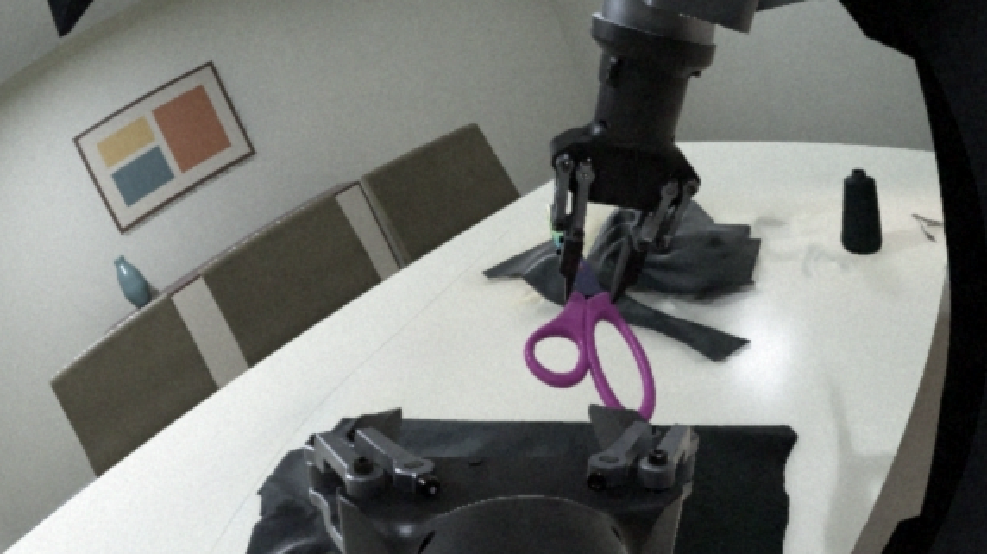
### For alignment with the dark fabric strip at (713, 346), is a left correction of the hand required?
No

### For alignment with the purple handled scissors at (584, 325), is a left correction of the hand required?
No

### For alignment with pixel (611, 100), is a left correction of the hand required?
No

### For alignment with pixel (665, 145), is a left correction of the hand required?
No

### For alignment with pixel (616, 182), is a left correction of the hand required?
No

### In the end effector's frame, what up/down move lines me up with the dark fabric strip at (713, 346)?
1.8 cm down.

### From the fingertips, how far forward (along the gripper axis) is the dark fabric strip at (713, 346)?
Approximately 29.0 cm.

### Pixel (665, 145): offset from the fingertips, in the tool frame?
9.5 cm right, 13.8 cm up, 2.6 cm forward.

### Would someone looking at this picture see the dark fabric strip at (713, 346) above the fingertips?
Yes.

